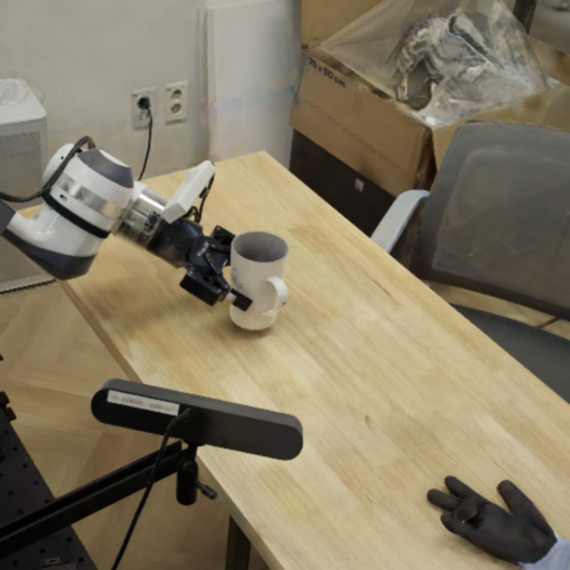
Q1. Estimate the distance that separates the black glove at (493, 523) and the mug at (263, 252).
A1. Somewhere around 1.7 ft.

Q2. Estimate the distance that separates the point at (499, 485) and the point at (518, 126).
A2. Somewhere around 2.6 ft.

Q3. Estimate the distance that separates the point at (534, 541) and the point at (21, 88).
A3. Somewhere around 5.7 ft.

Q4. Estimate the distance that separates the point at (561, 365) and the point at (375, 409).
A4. Somewhere around 2.0 ft.

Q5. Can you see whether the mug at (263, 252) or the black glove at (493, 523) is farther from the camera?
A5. That would be the mug.

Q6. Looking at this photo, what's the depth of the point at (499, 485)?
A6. 4.0 ft from the camera.

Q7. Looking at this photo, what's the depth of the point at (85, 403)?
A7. 7.3 ft from the camera.

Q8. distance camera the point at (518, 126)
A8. 5.8 ft, roughly.

